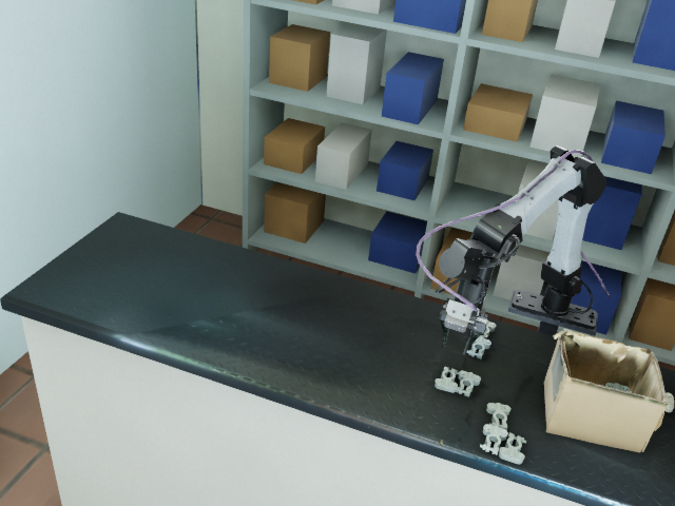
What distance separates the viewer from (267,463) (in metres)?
1.591

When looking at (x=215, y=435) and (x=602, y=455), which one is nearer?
(x=602, y=455)

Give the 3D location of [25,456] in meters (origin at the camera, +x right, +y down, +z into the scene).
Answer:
(-1.073, 0.703, 2.430)

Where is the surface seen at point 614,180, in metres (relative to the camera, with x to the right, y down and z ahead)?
(1.145, -0.299, 2.860)

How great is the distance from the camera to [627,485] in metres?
1.277

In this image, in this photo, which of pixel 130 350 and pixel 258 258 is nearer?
pixel 130 350

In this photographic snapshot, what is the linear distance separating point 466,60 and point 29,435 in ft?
7.005

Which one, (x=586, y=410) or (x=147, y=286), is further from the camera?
(x=147, y=286)

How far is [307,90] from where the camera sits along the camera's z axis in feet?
10.098

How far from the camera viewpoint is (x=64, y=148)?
2744mm

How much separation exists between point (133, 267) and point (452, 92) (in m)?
1.528

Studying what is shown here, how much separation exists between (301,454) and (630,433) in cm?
68.1

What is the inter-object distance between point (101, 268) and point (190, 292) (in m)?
0.238

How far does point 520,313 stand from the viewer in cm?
168.9

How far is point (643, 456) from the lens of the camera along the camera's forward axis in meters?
1.338

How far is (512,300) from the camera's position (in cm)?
171.7

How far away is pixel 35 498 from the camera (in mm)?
2297
